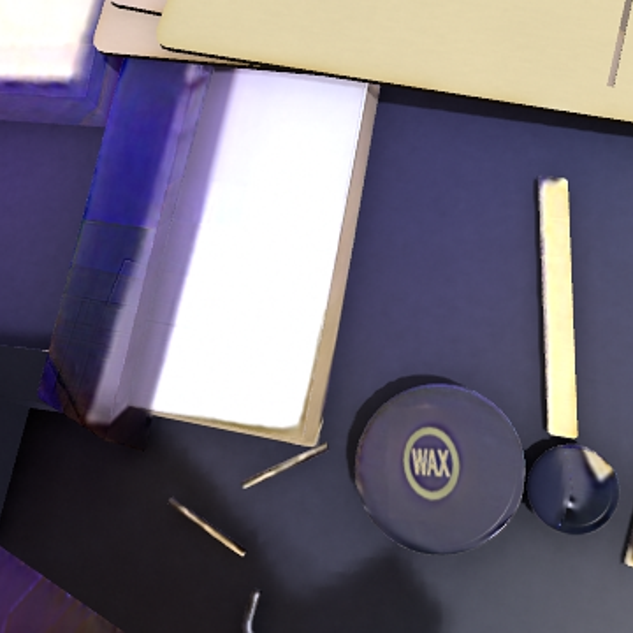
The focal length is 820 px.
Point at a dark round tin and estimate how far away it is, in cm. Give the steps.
Location: (472, 463)
Endpoints: (440, 383), (440, 555)
Apparent size = 555 - 383 = 172 px
True size ~ 5.3 cm
Depth = focal length * true size / apparent size = 820 * 5.3 / 172 = 25.3 cm
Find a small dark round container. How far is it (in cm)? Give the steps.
Location: (561, 496)
Endpoints: (527, 490), (618, 490)
Apparent size = 618 - 527 = 91 px
True size ~ 2.7 cm
Depth = focal length * true size / apparent size = 820 * 2.7 / 91 = 24.3 cm
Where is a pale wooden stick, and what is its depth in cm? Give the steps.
Location: (560, 320)
Endpoints: (553, 177), (562, 437)
Apparent size = sqrt((562 - 553)**2 + (437 - 177)**2) = 260 px
True size ~ 9.3 cm
Depth = focal length * true size / apparent size = 820 * 9.3 / 260 = 29.3 cm
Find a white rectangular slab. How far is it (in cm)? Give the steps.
Location: (261, 340)
Endpoints: (167, 235), (349, 267)
Apparent size = sqrt((349 - 167)**2 + (267 - 235)**2) = 185 px
True size ~ 7.1 cm
Depth = focal length * true size / apparent size = 820 * 7.1 / 185 = 31.5 cm
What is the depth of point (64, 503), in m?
0.317
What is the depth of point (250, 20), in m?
0.315
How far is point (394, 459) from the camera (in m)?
0.259
